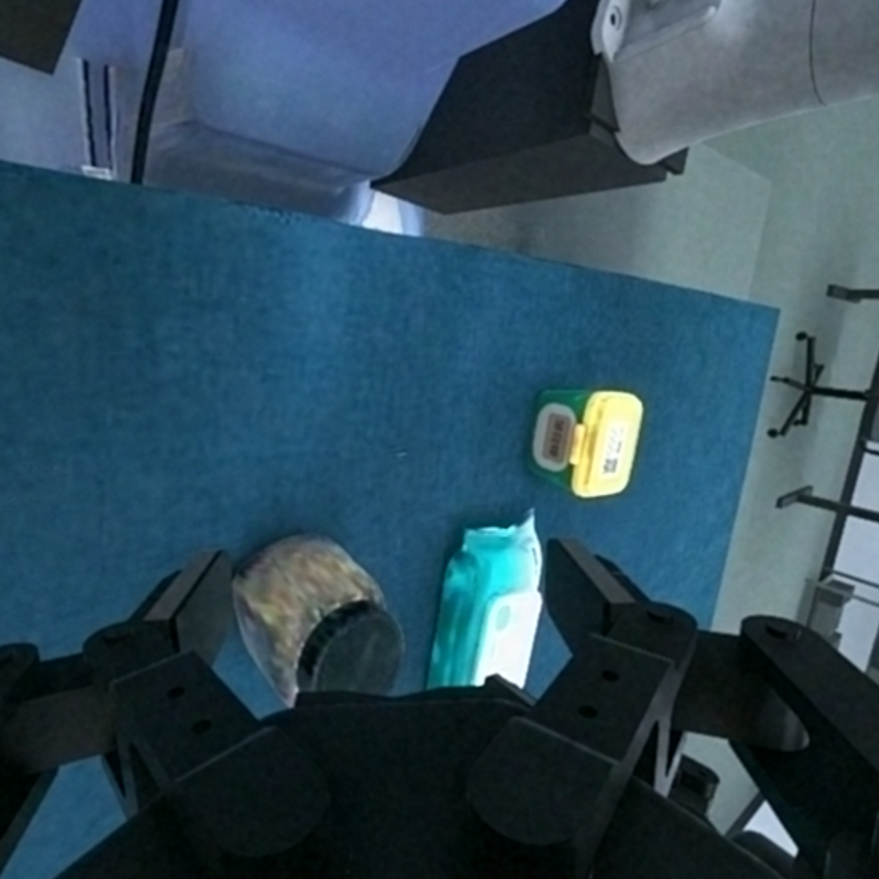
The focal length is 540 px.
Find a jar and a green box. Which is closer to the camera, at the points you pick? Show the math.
Jar: at (272, 611), depth ~ 30.0 cm
Green box: at (601, 431), depth ~ 44.1 cm
Compare the depths: 30.0 < 44.1
Answer: jar
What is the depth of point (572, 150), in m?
0.501
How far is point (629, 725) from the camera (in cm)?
6.7
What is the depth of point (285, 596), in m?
0.304
